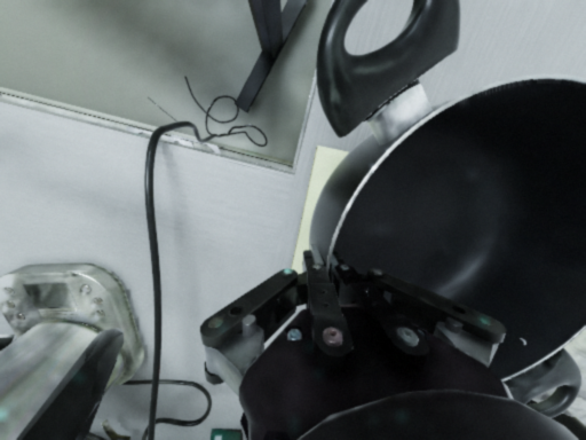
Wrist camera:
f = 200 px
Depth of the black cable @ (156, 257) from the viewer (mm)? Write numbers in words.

two hundred forty-four millimetres

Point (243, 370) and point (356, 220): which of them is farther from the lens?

point (356, 220)

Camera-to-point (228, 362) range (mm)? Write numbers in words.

seventy millimetres

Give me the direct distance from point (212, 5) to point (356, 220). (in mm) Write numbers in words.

one thousand two hundred eighty-three millimetres

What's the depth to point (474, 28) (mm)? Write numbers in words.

two hundred twenty-three millimetres

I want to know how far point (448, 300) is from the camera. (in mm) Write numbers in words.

ninety-six millimetres

